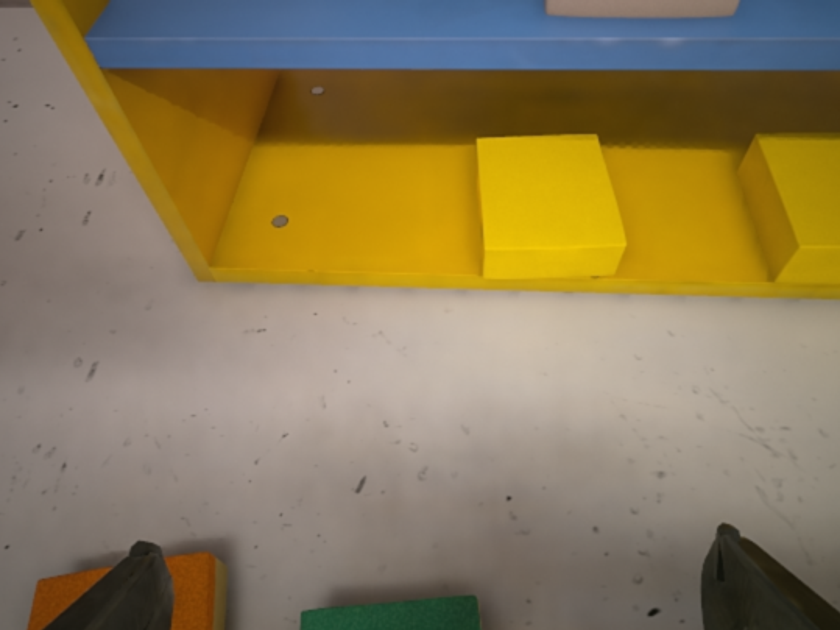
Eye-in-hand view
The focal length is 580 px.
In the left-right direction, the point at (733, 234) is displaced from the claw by 17.0 centimetres to the right.
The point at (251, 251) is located 26.6 centimetres from the end effector's fingertips.
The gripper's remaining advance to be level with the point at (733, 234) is 23.7 centimetres.
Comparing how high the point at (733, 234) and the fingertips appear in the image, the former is higher.
